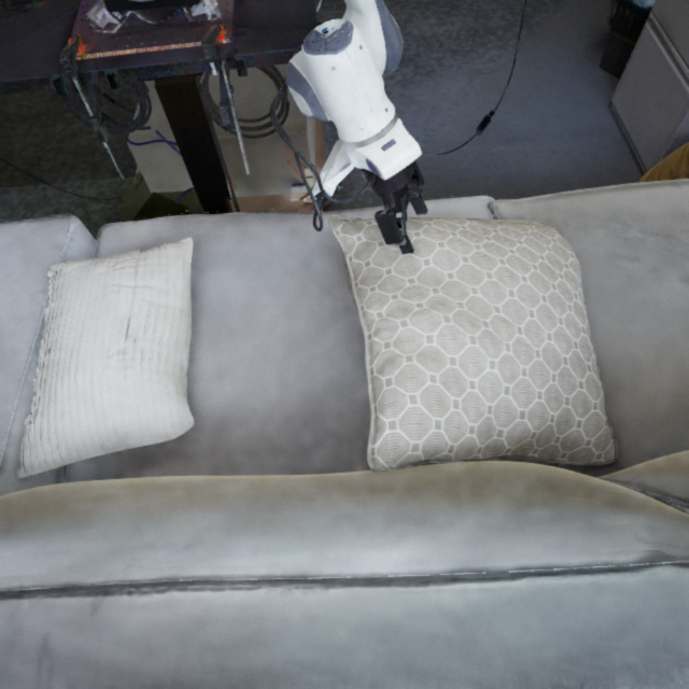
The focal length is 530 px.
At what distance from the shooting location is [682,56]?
58.84 inches

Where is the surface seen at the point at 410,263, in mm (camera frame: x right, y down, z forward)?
(110, -135, 881)

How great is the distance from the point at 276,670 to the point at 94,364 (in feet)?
2.022

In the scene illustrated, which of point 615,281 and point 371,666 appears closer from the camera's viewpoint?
point 371,666

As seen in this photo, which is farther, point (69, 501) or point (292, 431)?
point (292, 431)

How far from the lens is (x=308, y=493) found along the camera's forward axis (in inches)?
23.25

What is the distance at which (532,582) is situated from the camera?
414 mm

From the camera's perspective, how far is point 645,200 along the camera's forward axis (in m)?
1.119

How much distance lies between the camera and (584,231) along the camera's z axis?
109.3 cm

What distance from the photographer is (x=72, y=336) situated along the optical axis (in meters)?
0.882

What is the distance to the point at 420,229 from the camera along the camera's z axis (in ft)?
3.027

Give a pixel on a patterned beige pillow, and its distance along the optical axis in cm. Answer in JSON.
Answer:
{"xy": [435, 319], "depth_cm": 79.0}

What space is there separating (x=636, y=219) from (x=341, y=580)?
1002 millimetres

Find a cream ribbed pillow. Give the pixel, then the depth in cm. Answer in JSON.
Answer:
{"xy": [141, 376], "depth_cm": 87.0}

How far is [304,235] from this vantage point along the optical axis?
1138 millimetres

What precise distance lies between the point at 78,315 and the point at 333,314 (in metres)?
0.451

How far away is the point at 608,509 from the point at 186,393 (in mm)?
712

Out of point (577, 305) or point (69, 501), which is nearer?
point (69, 501)

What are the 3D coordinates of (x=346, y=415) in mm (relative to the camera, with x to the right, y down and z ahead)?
(3, 126, 951)
